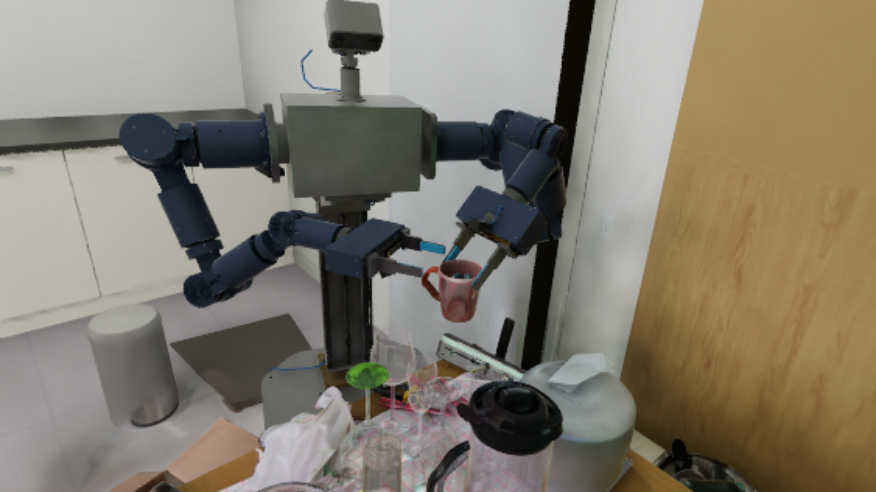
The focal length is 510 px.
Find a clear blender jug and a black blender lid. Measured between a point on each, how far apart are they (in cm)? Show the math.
Clear blender jug: at (515, 488), depth ≈ 75.5 cm
Black blender lid: at (520, 411), depth ≈ 75.7 cm
Difference in the image plane ≈ 11.2 cm
Depth difference = 75.7 − 75.5 = 0.2 cm
Distance = √(difference in the image plane² + depth difference²) = √(11.2² + 0.2²) = 11.2 cm
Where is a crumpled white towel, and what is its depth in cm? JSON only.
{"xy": [304, 452], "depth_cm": 94.3}
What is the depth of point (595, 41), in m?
1.401
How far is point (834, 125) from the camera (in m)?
1.065
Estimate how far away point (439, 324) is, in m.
2.085
